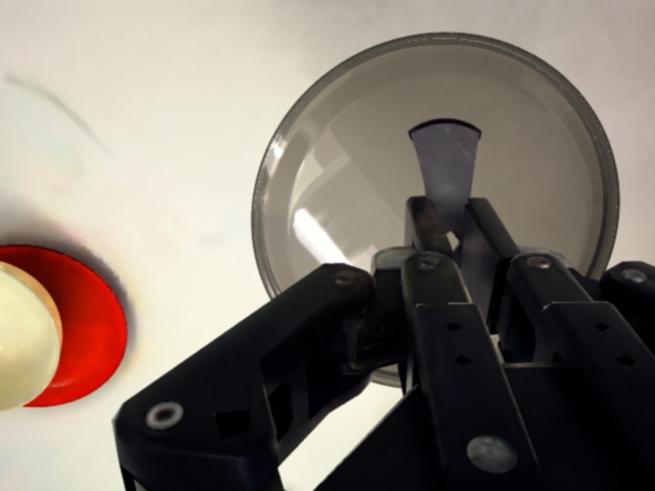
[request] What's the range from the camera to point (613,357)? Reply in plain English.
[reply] The depth is 9.0 cm.
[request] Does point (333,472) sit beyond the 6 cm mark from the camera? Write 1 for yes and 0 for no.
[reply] 1
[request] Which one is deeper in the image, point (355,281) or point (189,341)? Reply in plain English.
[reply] I'd go with point (189,341).
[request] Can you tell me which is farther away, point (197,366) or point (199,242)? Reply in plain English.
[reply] Point (199,242).
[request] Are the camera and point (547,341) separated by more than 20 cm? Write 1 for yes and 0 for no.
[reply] 0
